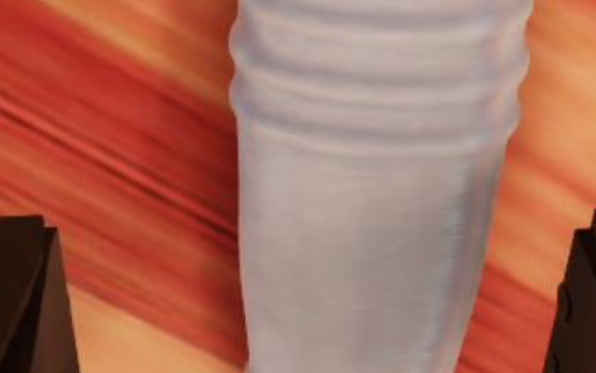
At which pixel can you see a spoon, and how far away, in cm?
[373, 98], 10.4 cm

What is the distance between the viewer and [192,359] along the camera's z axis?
150mm

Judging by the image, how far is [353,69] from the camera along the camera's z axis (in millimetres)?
103

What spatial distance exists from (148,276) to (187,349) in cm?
1.2

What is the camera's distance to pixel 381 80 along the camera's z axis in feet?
0.339

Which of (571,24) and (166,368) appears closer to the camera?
(571,24)

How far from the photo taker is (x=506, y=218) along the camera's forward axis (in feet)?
0.445

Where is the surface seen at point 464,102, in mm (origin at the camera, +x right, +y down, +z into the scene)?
(13, -7, 105)

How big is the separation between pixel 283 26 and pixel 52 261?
2.6 centimetres

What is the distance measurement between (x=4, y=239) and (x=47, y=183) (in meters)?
0.036

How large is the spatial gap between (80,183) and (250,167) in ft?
0.092

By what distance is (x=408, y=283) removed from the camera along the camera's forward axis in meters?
0.115

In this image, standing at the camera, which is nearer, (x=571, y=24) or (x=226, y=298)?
(x=571, y=24)

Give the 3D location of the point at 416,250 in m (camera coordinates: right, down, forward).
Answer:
(0.010, 0.005, 0.113)

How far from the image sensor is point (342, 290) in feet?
0.380

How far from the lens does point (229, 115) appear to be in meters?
0.127

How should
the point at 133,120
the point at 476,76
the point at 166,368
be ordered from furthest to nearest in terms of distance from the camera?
the point at 166,368, the point at 133,120, the point at 476,76

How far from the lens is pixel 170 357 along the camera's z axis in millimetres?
150
